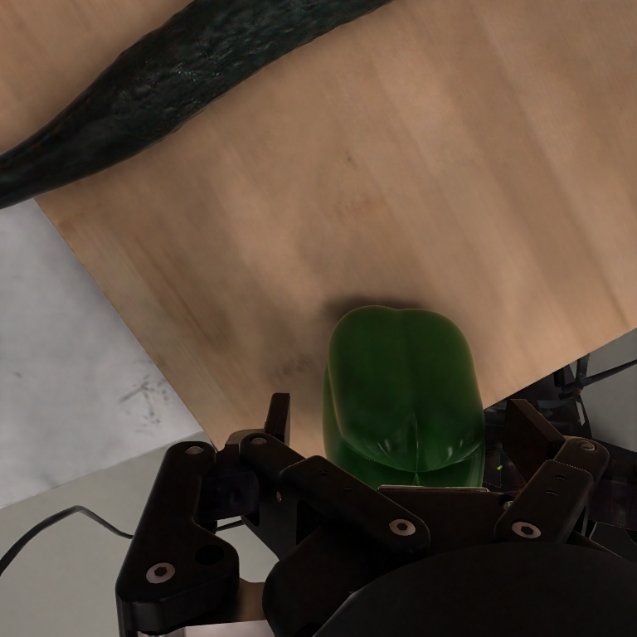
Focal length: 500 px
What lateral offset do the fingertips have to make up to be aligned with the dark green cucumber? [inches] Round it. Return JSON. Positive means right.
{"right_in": -3}
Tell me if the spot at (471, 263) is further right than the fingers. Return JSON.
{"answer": true}
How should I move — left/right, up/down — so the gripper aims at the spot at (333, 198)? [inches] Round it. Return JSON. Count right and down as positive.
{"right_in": -1, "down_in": -3}
